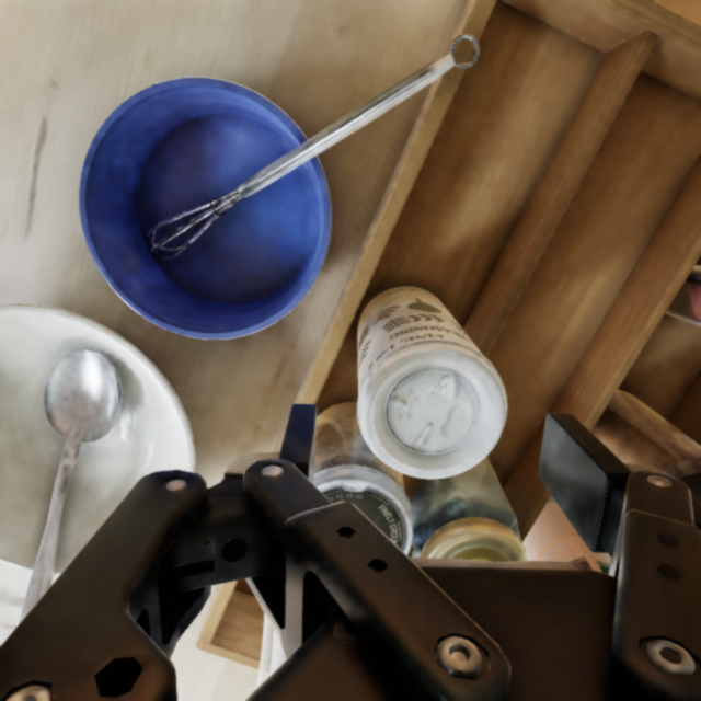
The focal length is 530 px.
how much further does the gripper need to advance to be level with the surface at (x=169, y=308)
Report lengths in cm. Roughly 10.0 cm.
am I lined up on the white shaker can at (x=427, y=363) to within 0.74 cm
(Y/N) N.
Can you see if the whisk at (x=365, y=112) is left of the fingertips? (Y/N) Y.
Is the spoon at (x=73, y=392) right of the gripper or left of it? Left.
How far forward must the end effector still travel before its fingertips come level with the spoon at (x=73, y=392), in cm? Roughly 12.0 cm.
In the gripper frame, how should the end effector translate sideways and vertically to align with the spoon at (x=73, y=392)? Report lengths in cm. Left by 17.0 cm, down by 3.3 cm.
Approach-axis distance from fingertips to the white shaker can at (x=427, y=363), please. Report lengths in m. Roughly 0.011 m.
